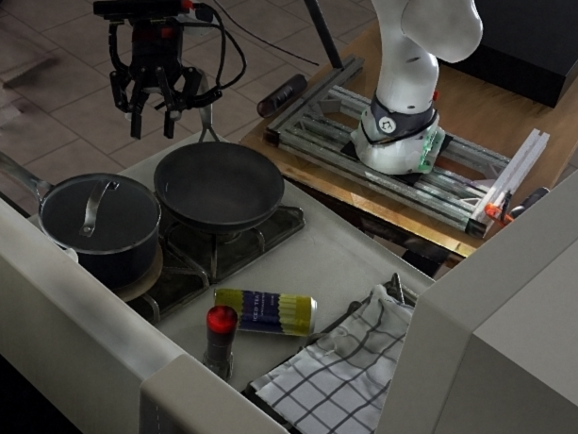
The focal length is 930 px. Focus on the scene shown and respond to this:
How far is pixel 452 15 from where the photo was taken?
163.2cm

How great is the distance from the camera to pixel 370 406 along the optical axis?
1.221 m

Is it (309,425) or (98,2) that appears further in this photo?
(98,2)

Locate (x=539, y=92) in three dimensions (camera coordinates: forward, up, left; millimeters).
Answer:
(2225, 295, -598)

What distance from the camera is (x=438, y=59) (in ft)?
7.610

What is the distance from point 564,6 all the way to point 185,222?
1.468 meters

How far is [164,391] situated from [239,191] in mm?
963

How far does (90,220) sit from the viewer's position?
1257 mm

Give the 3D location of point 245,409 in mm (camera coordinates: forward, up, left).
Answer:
(565, -117, 26)

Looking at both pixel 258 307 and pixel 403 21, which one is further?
pixel 403 21

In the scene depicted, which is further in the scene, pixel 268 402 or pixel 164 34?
pixel 164 34

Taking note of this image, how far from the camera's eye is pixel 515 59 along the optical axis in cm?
221.2

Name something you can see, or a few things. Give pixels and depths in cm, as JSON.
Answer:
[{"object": "can", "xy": [279, 309], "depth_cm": 131.1}, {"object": "dark grey frying pan", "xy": [239, 187], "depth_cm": 152.6}, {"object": "burner grate", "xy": [294, 214], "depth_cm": 154.7}, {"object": "glass saucepan lid", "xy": [84, 205], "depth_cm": 128.9}]

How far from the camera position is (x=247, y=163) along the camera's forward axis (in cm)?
154.8

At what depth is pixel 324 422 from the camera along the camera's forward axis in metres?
1.191

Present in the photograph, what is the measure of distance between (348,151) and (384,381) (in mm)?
765

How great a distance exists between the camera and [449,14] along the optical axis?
163.3cm

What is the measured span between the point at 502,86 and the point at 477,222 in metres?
0.579
